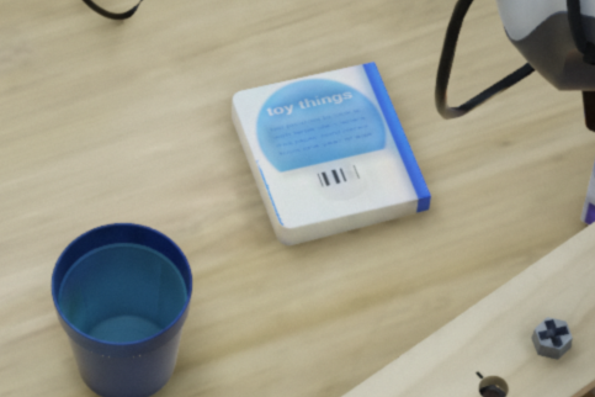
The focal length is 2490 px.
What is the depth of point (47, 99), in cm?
148.0
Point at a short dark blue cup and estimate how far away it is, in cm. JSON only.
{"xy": [129, 281], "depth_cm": 137.2}
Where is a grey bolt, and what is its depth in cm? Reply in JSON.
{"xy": [551, 337], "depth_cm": 125.6}
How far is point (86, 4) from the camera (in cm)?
147.3
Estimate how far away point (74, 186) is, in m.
1.447
